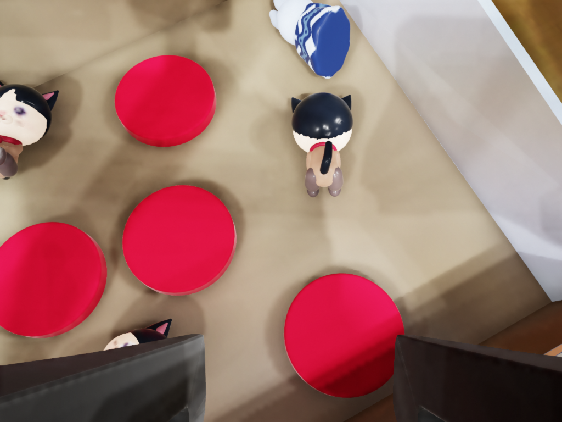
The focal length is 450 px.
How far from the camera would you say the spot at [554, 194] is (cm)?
15.6 cm
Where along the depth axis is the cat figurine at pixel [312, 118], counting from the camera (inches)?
7.2 in
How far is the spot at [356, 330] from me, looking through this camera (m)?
0.167 m
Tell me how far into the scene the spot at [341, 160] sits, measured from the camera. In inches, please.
7.9 in
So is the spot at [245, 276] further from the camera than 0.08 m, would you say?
yes
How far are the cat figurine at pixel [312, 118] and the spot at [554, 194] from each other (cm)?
9.2 cm
